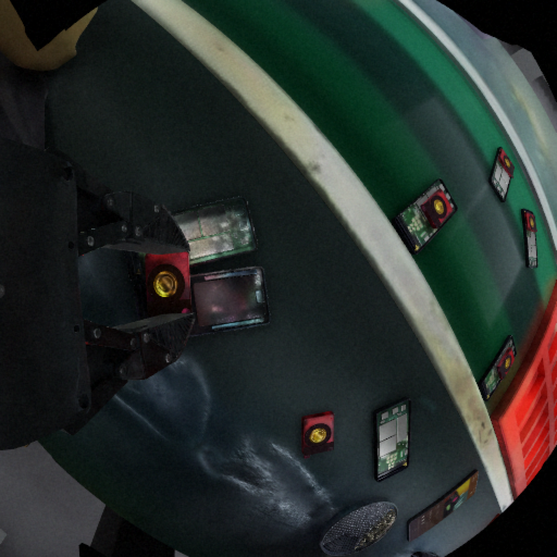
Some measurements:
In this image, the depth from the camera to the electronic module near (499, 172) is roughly 344 millimetres.
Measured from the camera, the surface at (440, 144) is 316 millimetres away.
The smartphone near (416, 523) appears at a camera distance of 284 millimetres.
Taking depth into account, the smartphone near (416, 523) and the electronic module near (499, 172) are 603 millimetres apart.
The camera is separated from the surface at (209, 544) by 219 millimetres.
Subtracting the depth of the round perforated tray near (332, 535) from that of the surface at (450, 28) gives 100 millimetres.
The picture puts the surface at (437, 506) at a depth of 294 millimetres.
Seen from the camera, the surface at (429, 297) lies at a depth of 288 millimetres.
